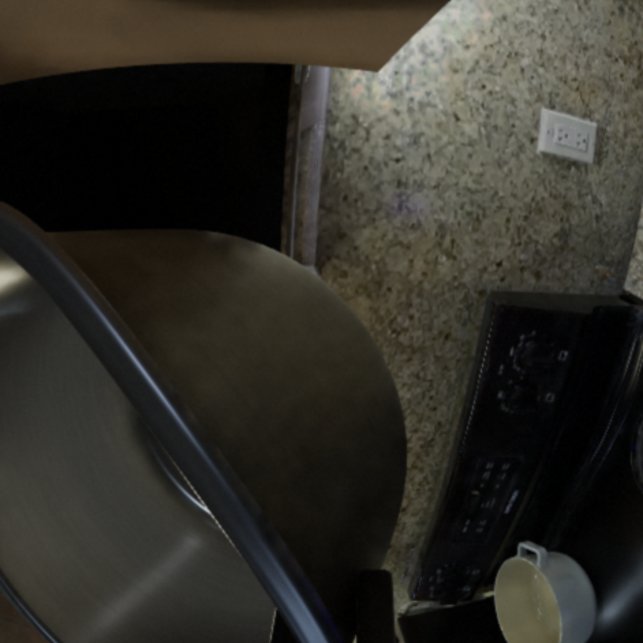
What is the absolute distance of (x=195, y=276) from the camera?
3.72 inches

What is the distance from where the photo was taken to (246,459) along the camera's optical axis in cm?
6.5

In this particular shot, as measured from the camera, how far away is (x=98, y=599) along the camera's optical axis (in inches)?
6.03

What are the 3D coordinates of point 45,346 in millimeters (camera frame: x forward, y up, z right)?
(174, -13, -137)

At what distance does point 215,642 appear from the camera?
0.483ft

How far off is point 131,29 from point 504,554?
1.05 metres

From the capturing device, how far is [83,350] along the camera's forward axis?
0.658 feet

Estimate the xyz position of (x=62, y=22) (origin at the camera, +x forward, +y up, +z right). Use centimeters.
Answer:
(11.8, 12.2, -11.3)

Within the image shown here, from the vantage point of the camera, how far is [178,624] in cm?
15.7

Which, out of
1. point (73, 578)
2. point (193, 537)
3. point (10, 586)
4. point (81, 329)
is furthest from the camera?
point (193, 537)

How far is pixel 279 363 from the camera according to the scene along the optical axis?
0.295 feet

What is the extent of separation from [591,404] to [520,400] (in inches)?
8.08

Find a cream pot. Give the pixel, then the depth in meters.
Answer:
(553, 601), 0.660 meters

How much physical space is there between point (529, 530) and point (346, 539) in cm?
91.1

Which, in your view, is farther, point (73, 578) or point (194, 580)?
point (194, 580)

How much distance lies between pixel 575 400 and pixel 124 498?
685 mm

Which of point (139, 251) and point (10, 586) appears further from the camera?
point (10, 586)

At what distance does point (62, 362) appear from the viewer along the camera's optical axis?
0.19 meters
